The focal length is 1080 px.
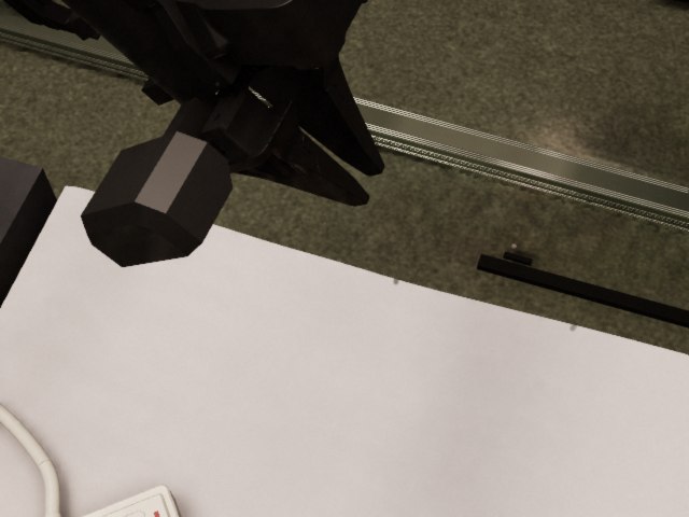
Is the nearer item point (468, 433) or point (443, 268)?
point (468, 433)

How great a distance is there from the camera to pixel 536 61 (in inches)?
66.76

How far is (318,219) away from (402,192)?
0.426 feet

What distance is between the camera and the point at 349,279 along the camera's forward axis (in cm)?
74.7

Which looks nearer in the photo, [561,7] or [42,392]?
[42,392]

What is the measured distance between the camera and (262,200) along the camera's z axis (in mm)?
1572

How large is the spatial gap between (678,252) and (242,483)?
100.7 centimetres

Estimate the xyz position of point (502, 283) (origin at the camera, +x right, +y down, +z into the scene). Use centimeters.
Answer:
(21.8, 3.5, 149.8)

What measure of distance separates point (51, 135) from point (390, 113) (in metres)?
0.513

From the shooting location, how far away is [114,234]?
1.349 ft

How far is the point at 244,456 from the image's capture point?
27.02 inches

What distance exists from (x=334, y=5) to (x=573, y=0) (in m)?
1.463

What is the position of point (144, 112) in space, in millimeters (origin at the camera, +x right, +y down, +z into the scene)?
(-305, -223, 1655)

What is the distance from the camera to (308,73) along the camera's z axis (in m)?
0.461

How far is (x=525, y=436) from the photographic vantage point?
2.262ft

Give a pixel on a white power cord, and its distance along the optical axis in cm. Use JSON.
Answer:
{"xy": [10, 425], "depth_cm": 68.8}

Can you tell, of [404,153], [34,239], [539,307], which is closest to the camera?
[34,239]

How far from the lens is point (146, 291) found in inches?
29.33
